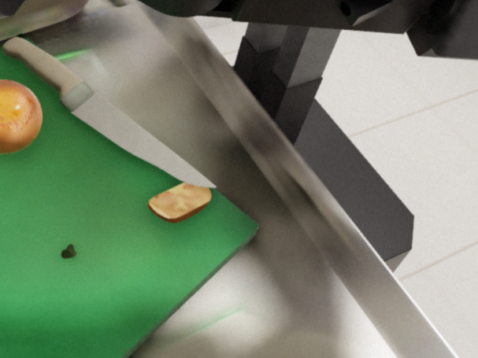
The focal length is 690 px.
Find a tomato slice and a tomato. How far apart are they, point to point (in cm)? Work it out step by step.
Tomato slice: at (187, 201), depth ≈ 59.6 cm
Tomato: at (5, 112), depth ≈ 58.1 cm
Offset in the image plane ≈ 17.2 cm
Depth offset = 59.6 - 58.1 = 1.5 cm
Straight-line distance = √(offset in the image plane² + depth offset²) = √(17.2² + 1.5²) = 17.3 cm
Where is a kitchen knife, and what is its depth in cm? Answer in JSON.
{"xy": [105, 123], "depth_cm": 64.7}
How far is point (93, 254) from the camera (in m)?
0.565
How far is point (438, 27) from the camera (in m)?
0.354
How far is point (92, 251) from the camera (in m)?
0.567
